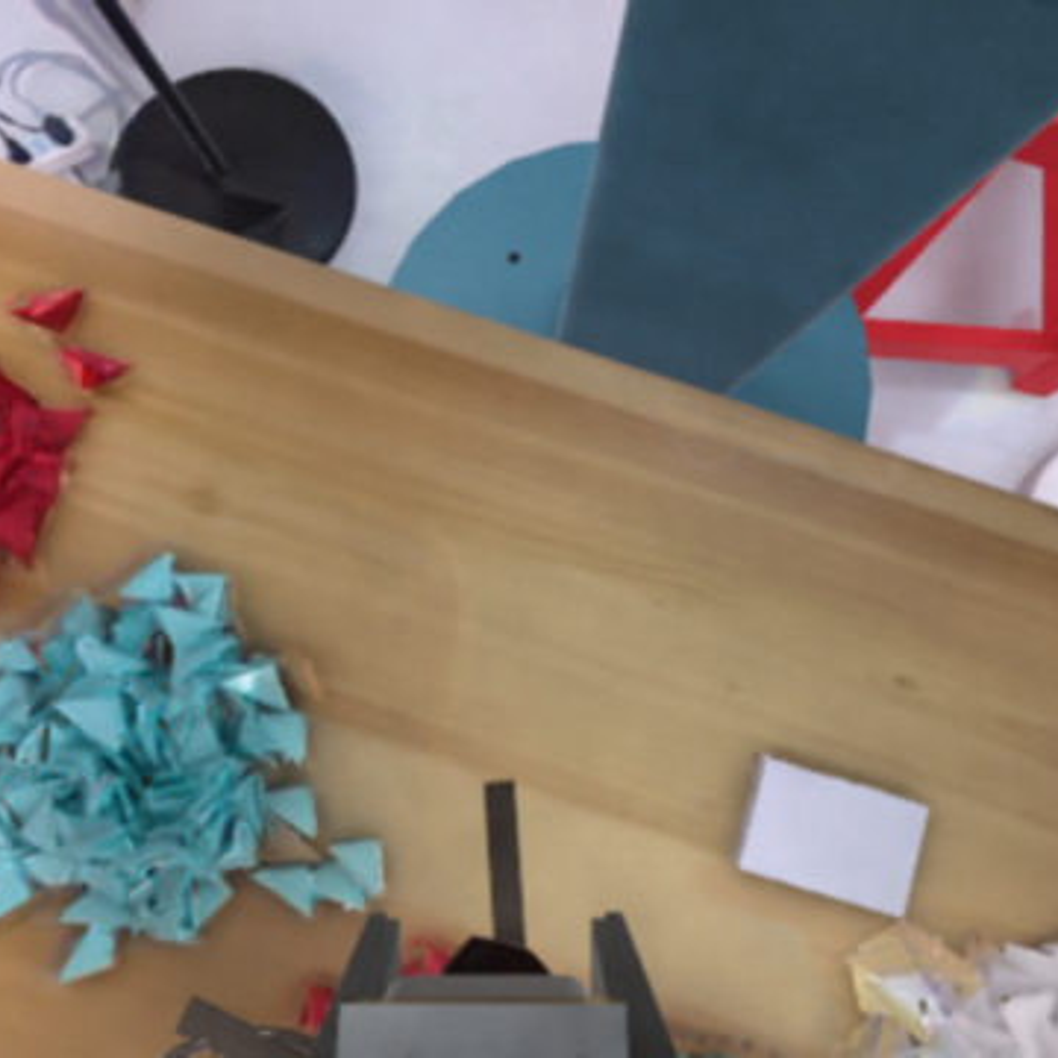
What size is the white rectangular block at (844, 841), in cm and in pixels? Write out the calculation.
Physical size: about 6.3 cm
Endpoints: (754, 814), (916, 863)
Apparent size = sqrt((916 - 754)^2 + (863 - 814)^2) = 169 px
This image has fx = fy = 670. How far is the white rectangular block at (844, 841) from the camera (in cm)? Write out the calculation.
Distance = focal length * physical size / apparent size = 670 * 6.3 / 169 = 25.0 cm
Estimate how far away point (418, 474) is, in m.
0.27
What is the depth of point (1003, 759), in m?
0.26
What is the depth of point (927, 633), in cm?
26.5
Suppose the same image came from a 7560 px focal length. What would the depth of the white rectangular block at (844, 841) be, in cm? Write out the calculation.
Distance = focal length * physical size / apparent size = 7560 * 6.3 / 169 = 281.8 cm
